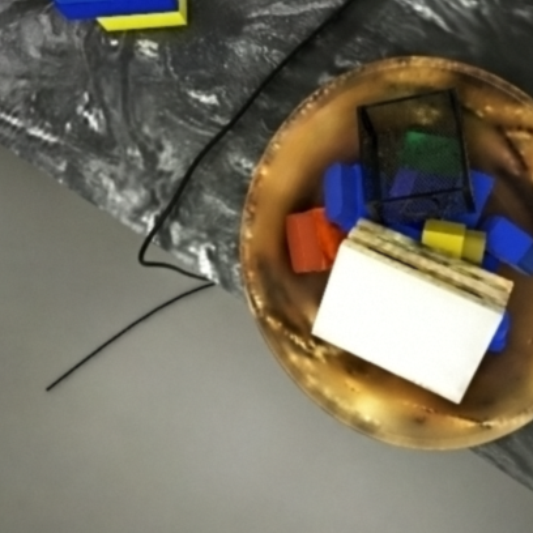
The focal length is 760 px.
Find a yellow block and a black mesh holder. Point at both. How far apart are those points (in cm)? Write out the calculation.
Yellow block: at (443, 238), depth ≈ 72.6 cm
Black mesh holder: at (366, 122), depth ≈ 78.5 cm
Gap in the image plane ≈ 13.5 cm
Depth gap = 78.5 - 72.6 = 5.9 cm
Total distance = √(gap in the image plane² + depth gap²) = √(13.5² + 5.9²) = 14.7 cm
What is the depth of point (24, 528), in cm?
179.6
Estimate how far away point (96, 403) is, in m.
1.816
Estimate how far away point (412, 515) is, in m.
1.702
